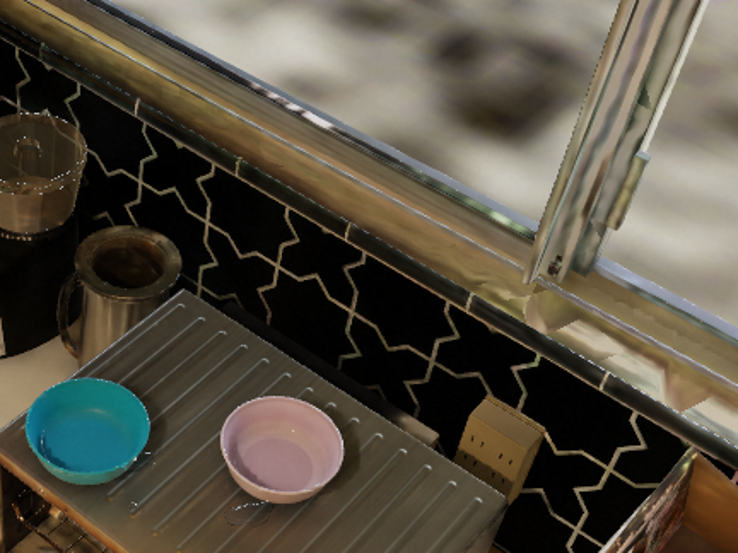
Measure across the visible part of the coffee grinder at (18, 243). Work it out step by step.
Physical span ≈ 31.5 cm
Opposite edges: (6, 358), (32, 112)
Apparent span = √((32 - 6)² + (358 - 112)²) = 247 px
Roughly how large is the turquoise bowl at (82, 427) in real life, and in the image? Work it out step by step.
Physical span ≈ 11.4 cm
Opposite edges: (25, 431), (148, 431)
Apparent span = 148 - 25 = 123 px
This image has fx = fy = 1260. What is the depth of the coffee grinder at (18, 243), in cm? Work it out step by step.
Depth = focal length · physical span / apparent span = 1260 · 31.5 / 247 = 160.7 cm
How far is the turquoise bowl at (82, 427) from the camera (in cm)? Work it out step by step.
Depth = focal length · physical span / apparent span = 1260 · 11.4 / 123 = 116.8 cm
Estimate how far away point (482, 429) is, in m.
1.330
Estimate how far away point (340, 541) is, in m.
1.160
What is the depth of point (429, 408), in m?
1.427
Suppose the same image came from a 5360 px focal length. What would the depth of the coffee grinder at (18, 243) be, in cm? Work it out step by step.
Depth = focal length · physical span / apparent span = 5360 · 31.5 / 247 = 683.6 cm
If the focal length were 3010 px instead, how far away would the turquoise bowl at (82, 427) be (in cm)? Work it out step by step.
Depth = focal length · physical span / apparent span = 3010 · 11.4 / 123 = 279.0 cm
